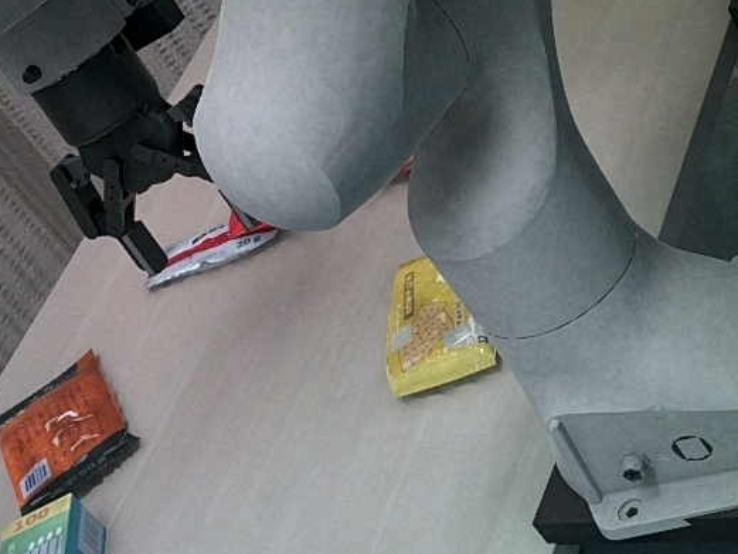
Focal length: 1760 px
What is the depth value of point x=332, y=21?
about 84.3 centimeters

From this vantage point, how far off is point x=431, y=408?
about 127.7 centimeters

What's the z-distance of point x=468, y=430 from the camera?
about 123.7 centimeters

